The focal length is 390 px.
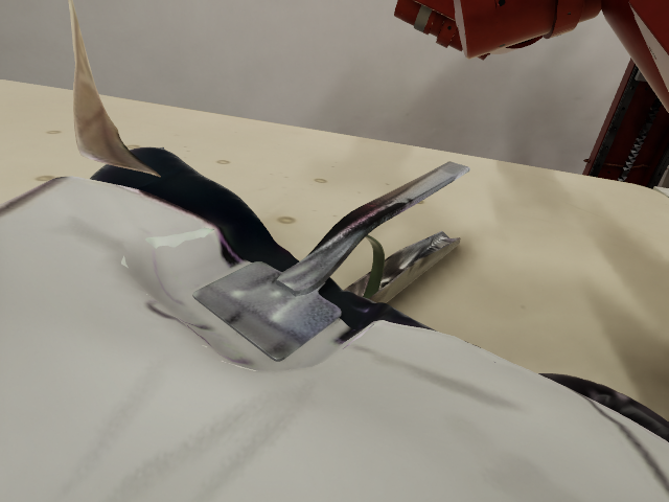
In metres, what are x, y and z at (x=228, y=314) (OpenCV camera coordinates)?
(-0.040, 0.024, 0.150)

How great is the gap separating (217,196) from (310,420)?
0.145 m

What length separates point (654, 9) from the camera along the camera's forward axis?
0.099 metres

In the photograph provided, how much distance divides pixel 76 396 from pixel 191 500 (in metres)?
0.036

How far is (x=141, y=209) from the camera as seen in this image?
0.554 ft

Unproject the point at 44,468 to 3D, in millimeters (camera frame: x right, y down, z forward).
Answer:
(-59, 44, 80)

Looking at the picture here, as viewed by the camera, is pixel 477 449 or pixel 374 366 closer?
pixel 477 449

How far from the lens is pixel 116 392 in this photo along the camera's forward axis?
0.090 meters

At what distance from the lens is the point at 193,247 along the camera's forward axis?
172 millimetres

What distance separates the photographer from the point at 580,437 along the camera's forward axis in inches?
3.42

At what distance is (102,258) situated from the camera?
0.447 ft

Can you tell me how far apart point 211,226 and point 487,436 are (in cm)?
14.0

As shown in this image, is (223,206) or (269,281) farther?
(223,206)

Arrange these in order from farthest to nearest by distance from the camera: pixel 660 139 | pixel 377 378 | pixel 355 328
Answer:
pixel 660 139, pixel 355 328, pixel 377 378

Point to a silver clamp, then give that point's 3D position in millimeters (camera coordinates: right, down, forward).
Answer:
(293, 295), at (-17, 18, 162)

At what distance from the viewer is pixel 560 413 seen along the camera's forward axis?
92 mm

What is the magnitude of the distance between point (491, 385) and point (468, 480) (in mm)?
29

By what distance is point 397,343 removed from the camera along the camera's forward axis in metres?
0.120
